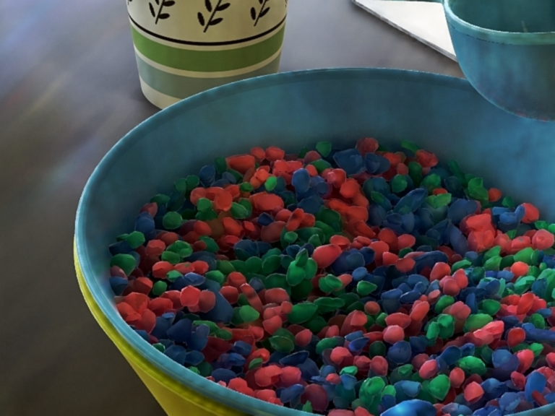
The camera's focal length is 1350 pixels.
The distance between the lens and the red stone near (324, 252) is 40.8 cm.
Checking the point at (1, 251) against the point at (514, 338), the one with less depth is the point at (514, 338).
Of the point at (475, 183) and the point at (322, 413), the camera is farther from the point at (475, 183).
Of the point at (196, 69) and the point at (280, 237), the lower depth value goes to the point at (280, 237).
Measured in 3D, the distance from the point at (475, 183) to the red stone near (324, 252) is 6.7 cm.
The scene depth at the point at (88, 321) is 45.9 cm.
The direct distance between the point at (196, 69) and the point at (322, 413) works out to 21.2 cm.
